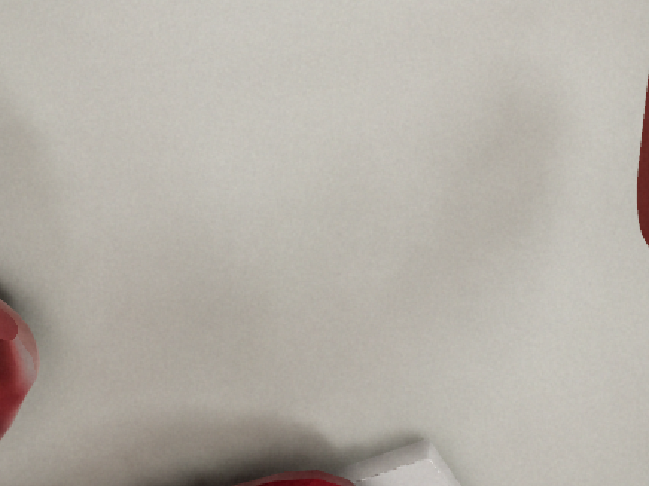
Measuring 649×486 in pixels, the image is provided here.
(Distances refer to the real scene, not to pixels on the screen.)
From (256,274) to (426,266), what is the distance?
46mm

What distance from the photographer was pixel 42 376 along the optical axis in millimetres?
283

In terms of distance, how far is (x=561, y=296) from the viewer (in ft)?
0.83

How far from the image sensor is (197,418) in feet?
0.95

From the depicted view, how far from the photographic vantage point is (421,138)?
0.23 m

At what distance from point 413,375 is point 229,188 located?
8.0cm

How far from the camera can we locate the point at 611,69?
21.4 centimetres

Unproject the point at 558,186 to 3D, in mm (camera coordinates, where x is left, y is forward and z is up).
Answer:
(-59, 233, 14)

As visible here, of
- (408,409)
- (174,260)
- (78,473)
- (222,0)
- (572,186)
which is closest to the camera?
(222,0)

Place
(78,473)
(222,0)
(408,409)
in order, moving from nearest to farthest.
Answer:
(222,0) → (408,409) → (78,473)

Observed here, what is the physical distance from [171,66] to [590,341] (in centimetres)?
13.6

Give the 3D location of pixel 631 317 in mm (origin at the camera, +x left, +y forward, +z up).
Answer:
(-85, 255, -20)

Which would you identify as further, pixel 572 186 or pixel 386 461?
pixel 386 461

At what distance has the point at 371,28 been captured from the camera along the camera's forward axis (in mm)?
212

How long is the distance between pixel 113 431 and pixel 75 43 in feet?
0.43

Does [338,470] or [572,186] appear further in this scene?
[338,470]

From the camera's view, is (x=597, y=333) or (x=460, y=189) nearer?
(x=460, y=189)

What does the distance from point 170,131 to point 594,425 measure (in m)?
0.15

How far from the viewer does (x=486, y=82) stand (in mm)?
218

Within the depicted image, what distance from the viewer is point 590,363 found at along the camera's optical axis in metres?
0.27

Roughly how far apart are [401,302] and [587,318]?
0.169 feet

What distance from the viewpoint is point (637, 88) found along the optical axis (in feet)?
0.71

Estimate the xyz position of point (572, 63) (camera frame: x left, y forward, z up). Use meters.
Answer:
(-0.057, 0.214, 0.041)
